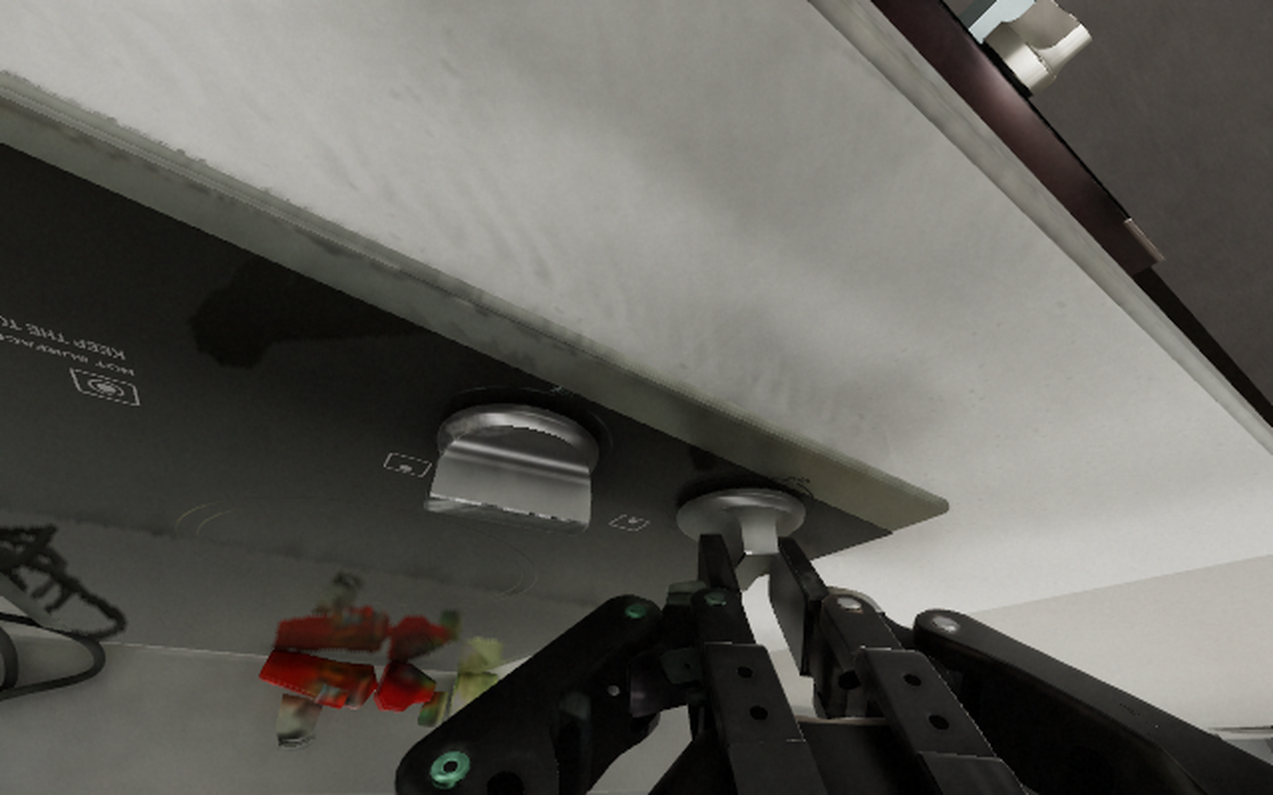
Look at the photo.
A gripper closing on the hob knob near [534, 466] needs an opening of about four centimetres.
